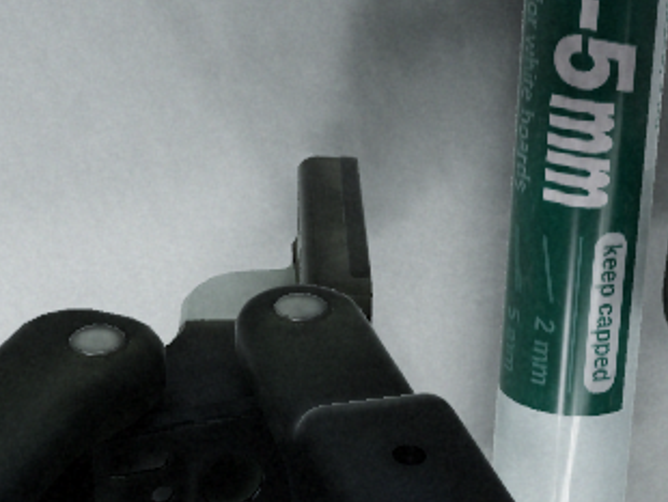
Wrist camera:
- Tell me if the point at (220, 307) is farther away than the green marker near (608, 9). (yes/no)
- no
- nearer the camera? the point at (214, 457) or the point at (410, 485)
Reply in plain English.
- The point at (410, 485), by the look of it.
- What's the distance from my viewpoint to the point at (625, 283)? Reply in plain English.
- It's about 0.176 metres away.
